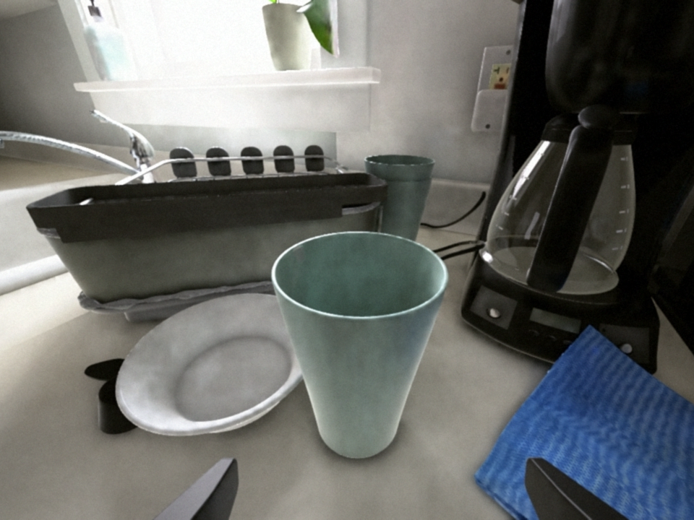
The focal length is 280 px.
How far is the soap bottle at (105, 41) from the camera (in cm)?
72.5
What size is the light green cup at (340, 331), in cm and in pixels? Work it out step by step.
Real size ≈ 11.2 cm
Edge pixels: (313, 409), (375, 232)
Apparent size = √((375 - 313)² + (409 - 232)²) = 188 px
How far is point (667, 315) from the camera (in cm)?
33.2
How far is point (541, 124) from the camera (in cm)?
32.8
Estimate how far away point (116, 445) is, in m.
0.188
